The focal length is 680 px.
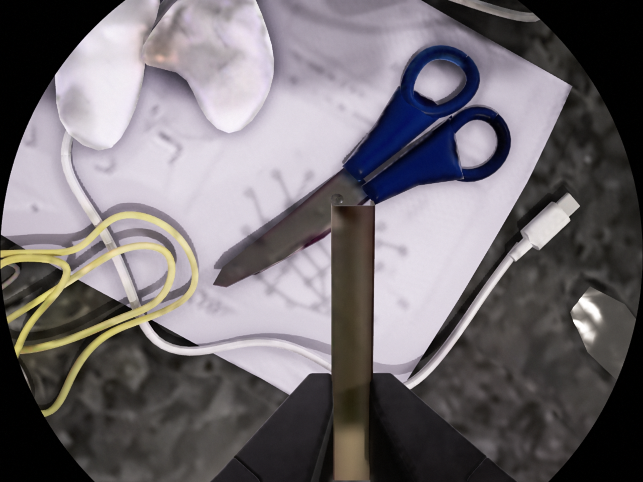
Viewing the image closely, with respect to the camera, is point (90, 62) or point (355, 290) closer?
point (355, 290)

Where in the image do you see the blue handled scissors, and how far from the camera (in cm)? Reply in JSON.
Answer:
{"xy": [409, 112], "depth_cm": 26.2}

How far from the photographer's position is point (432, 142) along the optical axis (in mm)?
263

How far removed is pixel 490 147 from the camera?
0.27 meters

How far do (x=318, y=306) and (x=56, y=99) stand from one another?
0.12m

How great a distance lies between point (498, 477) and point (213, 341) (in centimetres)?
18.9

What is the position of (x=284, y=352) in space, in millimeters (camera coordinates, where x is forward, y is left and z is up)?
(264, 14, -43)

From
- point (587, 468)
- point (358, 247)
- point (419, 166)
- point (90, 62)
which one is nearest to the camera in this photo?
point (587, 468)

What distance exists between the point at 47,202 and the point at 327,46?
11.9 cm

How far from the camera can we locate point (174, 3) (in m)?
0.24

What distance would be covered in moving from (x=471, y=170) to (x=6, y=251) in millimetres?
174

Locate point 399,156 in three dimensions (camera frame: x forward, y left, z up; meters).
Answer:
(0.267, -0.030, 0.033)

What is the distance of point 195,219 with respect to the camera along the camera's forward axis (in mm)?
258

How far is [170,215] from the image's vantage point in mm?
257

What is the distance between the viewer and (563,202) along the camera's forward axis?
27.1 cm

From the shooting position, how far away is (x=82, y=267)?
0.831ft

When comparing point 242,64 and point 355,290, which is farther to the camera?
point 242,64

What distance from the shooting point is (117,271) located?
0.26m
